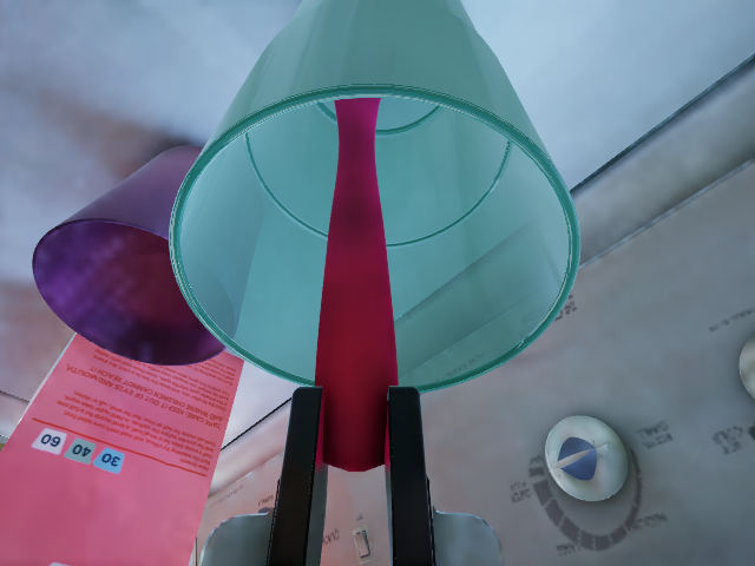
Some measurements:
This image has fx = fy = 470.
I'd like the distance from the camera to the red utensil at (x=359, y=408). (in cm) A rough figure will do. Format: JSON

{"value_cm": 11}

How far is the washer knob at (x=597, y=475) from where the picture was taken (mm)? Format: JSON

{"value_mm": 219}

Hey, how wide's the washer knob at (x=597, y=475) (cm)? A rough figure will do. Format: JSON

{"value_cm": 4}

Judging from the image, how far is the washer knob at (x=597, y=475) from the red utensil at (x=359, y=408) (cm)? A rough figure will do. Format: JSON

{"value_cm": 17}

